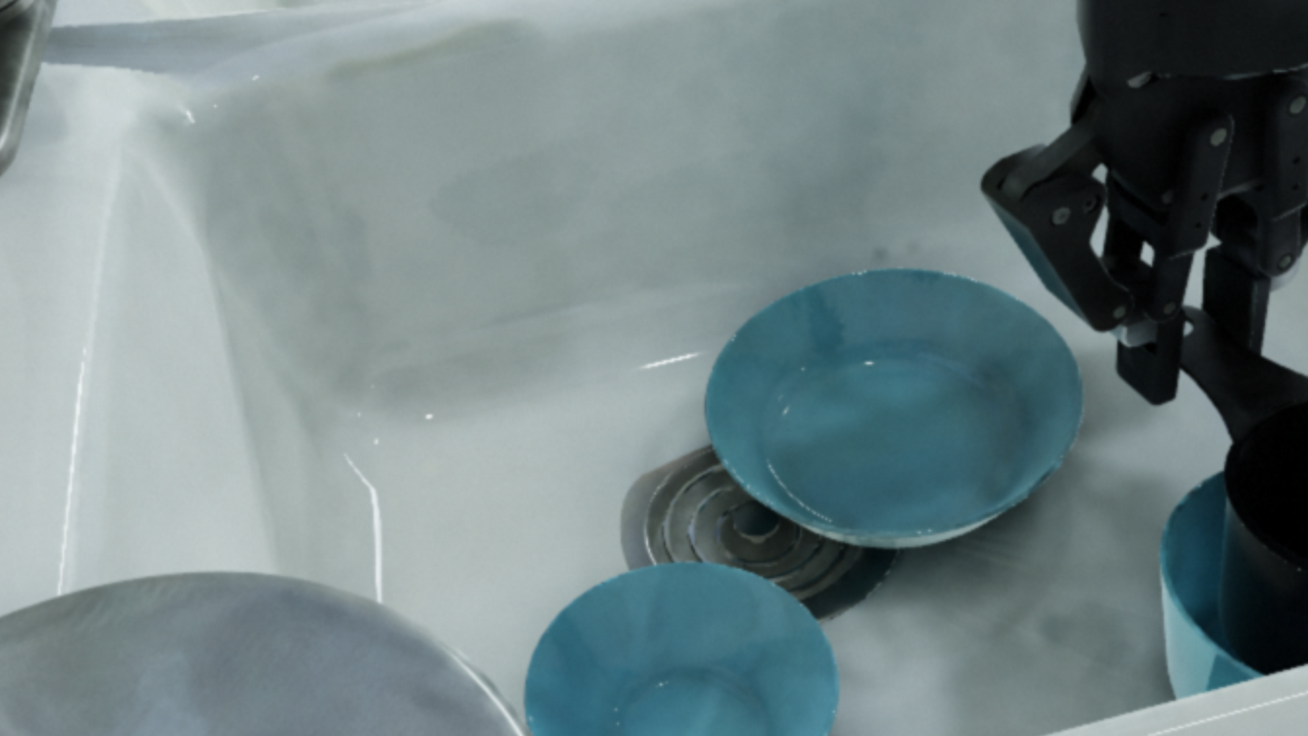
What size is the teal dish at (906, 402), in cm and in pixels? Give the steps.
True size ≈ 14.2 cm
Opposite edges: (705, 407), (1083, 407)
Apparent size = 1083 − 705 = 378 px
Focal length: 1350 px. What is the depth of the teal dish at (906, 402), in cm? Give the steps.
Depth = focal length × true size / apparent size = 1350 × 14.2 / 378 = 50.7 cm
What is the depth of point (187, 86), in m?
0.508
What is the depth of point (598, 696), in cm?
46.0
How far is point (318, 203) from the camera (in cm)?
54.2
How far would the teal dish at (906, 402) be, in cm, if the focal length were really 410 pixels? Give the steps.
Depth = focal length × true size / apparent size = 410 × 14.2 / 378 = 15.4 cm
